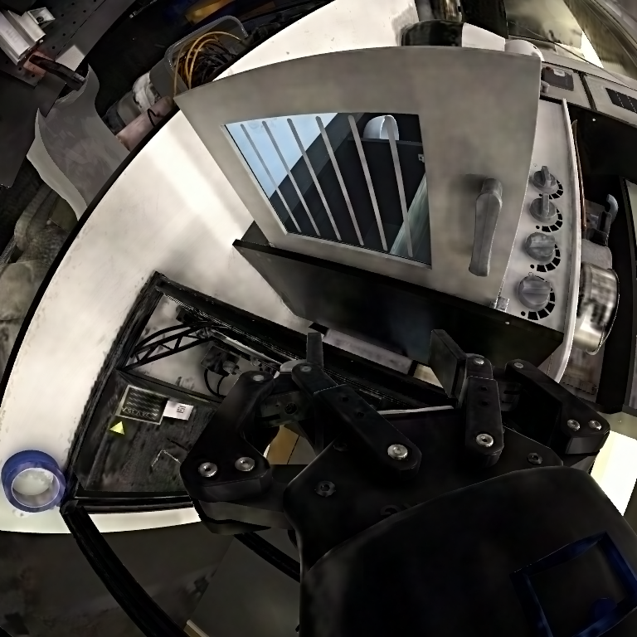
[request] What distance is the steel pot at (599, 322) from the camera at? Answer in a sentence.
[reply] That's 264 millimetres.
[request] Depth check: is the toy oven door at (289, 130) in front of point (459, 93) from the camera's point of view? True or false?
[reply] False.
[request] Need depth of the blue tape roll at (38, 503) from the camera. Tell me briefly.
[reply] Somewhere near 267 millimetres.
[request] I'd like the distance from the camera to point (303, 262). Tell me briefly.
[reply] Roughly 446 millimetres.
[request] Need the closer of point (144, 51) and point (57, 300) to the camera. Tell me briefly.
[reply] point (57, 300)
